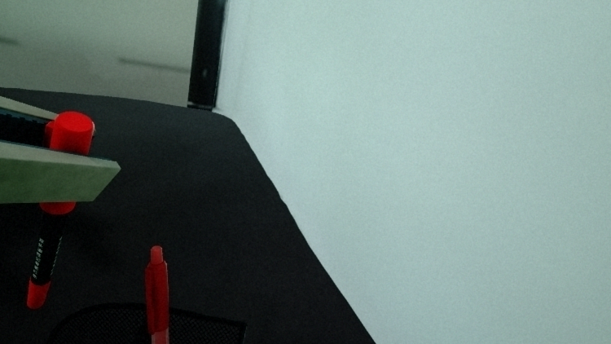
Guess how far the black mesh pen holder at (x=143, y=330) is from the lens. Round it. 8 inches
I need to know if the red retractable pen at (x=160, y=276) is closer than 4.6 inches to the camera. no
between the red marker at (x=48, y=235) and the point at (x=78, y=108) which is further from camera the point at (x=78, y=108)
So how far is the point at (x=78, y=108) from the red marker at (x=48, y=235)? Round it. 26 inches
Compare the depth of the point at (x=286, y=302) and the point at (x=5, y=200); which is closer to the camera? the point at (x=5, y=200)
